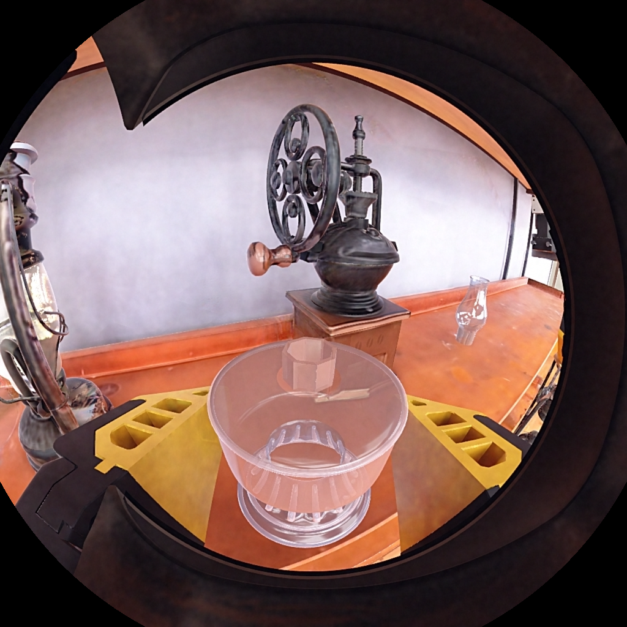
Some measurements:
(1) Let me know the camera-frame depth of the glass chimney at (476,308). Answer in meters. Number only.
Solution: 0.290
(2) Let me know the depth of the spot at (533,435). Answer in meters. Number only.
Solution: 0.498
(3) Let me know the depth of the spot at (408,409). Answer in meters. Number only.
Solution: 0.075
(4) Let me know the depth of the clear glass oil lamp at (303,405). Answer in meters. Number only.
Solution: 0.066
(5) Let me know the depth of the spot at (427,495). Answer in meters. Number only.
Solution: 0.052
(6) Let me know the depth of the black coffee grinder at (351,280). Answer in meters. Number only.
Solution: 0.189
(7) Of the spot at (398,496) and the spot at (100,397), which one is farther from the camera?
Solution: spot at (100,397)
